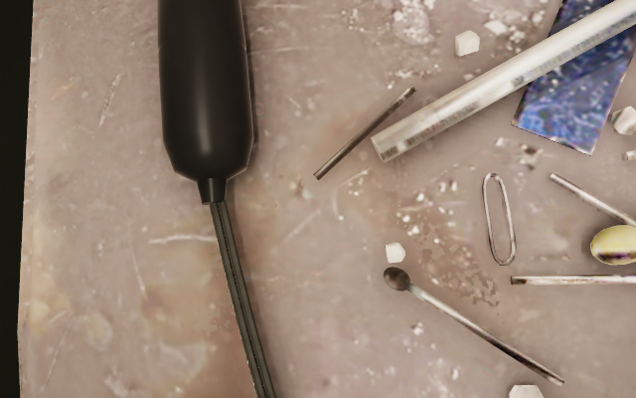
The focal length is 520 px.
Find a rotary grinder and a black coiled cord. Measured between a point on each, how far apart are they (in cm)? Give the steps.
Rotary grinder: at (204, 111), depth ≈ 12.8 cm
Black coiled cord: at (254, 358), depth ≈ 13.0 cm
Gap in the image plane ≈ 6.3 cm
Depth gap = 13.0 - 12.8 = 0.2 cm
Total distance = √(gap in the image plane² + depth gap²) = √(6.3² + 0.2²) = 6.3 cm
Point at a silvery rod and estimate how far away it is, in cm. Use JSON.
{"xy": [389, 139], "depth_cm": 13.6}
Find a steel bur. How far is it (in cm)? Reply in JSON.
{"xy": [561, 279], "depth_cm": 13.0}
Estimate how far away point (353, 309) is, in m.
0.140
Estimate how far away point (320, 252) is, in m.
0.143
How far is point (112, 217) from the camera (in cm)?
15.4
